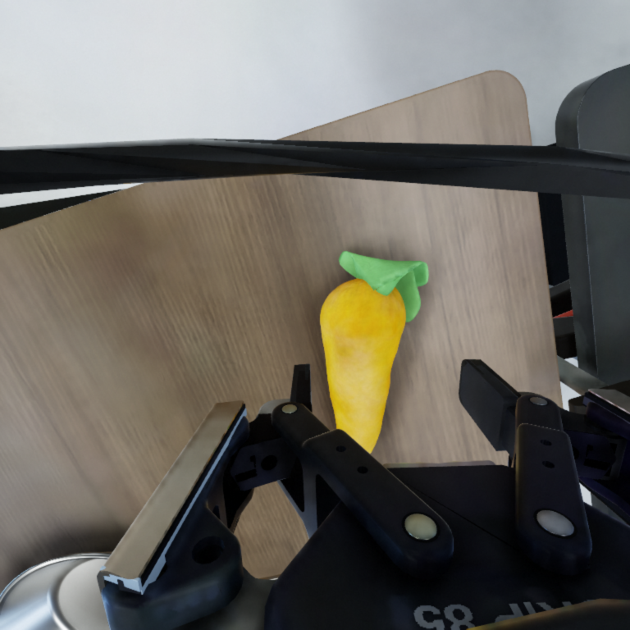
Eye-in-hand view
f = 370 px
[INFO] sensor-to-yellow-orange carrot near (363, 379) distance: 18 centimetres
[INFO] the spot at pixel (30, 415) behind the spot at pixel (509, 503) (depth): 14 centimetres
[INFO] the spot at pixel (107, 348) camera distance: 21 centimetres
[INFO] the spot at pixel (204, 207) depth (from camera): 19 centimetres
